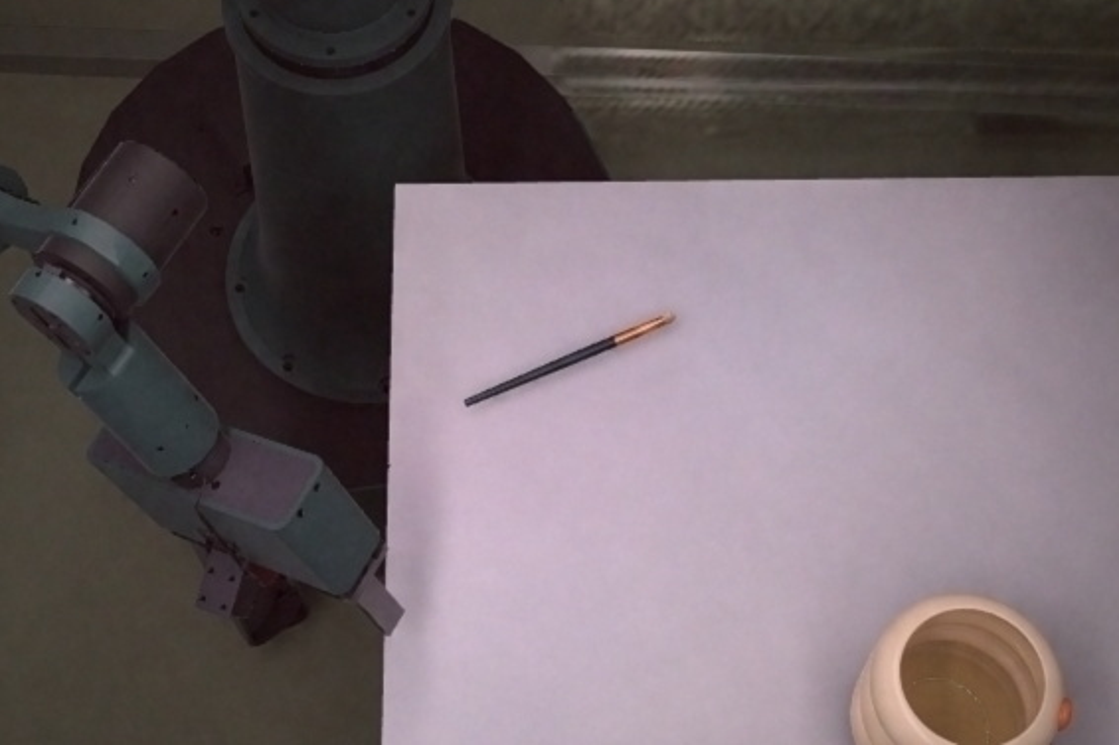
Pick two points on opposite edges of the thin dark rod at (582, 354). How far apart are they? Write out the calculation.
Physical span ≈ 14.7 cm
Opposite edges: (465, 404), (675, 315)
Span in the image = sqrt((675 - 465)^2 + (404 - 315)^2) = 228 px
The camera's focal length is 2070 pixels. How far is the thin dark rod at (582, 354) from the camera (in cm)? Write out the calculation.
Depth = focal length * physical span / span in the image = 2070 * 14.7 / 228 = 133.5 cm
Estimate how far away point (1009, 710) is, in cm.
120.6
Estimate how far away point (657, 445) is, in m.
1.29
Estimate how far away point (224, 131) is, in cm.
180.9
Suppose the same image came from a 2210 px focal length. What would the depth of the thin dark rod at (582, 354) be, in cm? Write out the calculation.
Depth = focal length * physical span / span in the image = 2210 * 14.7 / 228 = 142.5 cm
